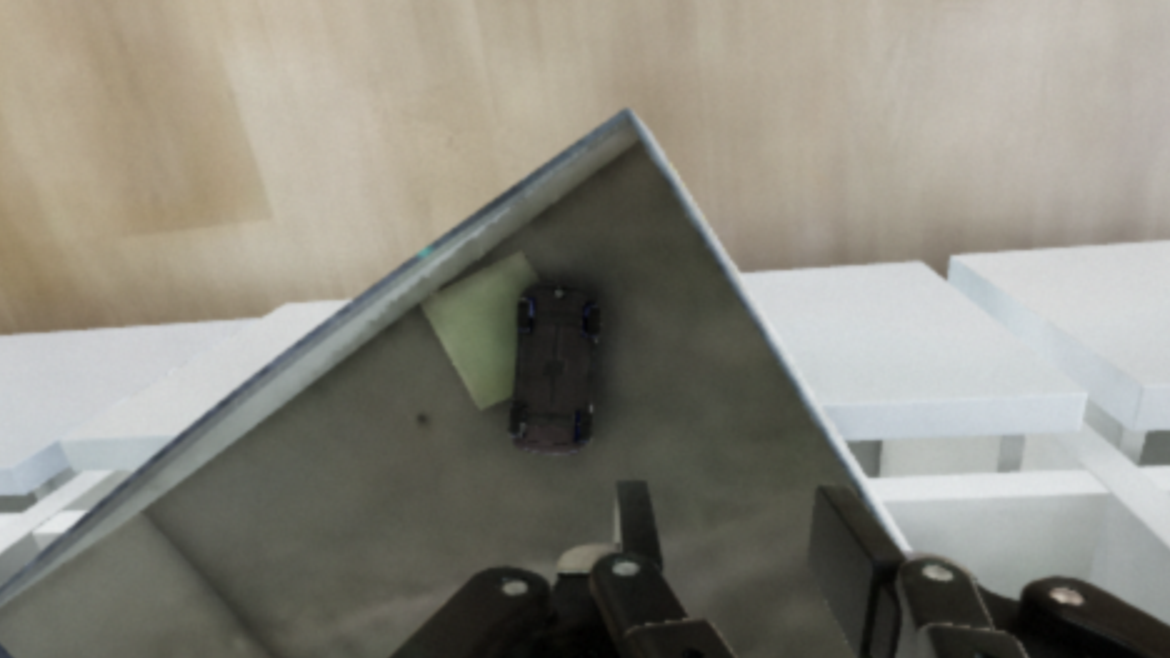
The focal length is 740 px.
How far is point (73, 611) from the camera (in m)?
0.31
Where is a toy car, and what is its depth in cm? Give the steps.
Position in the image: (543, 318)
Opposite edges: (547, 455), (561, 280)
Size in the image = √((561 - 547)² + (455 - 280)²) = 176 px
Actual size ≈ 6.9 cm
Distance from the camera = focal length · actual size / size in the image = 740 · 6.9 / 176 = 29.0 cm
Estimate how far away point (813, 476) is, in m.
0.32
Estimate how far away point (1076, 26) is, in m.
0.58
